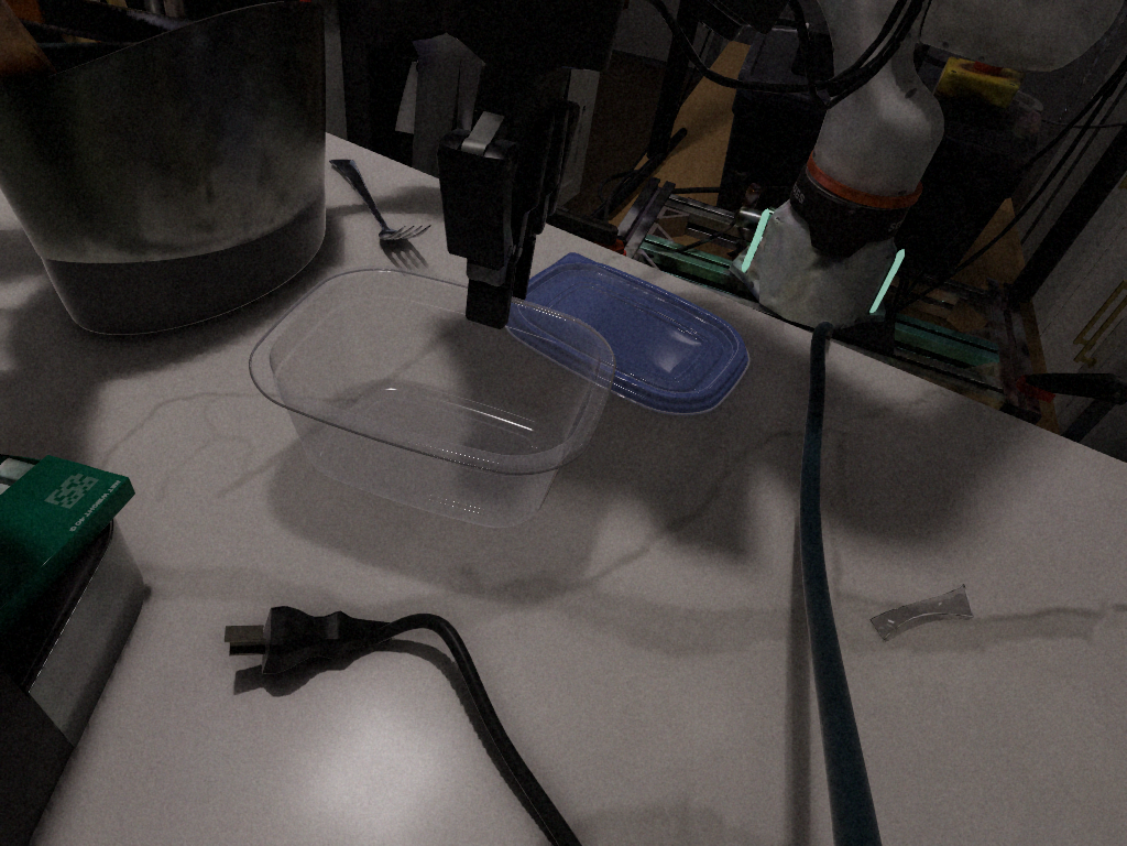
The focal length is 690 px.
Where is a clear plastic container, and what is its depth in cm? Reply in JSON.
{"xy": [436, 382], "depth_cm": 39.1}
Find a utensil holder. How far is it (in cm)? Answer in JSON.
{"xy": [110, 149], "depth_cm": 32.0}
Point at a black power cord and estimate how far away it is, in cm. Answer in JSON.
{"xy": [307, 635], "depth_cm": 26.4}
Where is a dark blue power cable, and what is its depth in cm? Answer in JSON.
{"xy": [839, 748], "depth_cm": 15.7}
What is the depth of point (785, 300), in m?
0.78
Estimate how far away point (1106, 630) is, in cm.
34.5
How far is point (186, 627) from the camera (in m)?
0.28
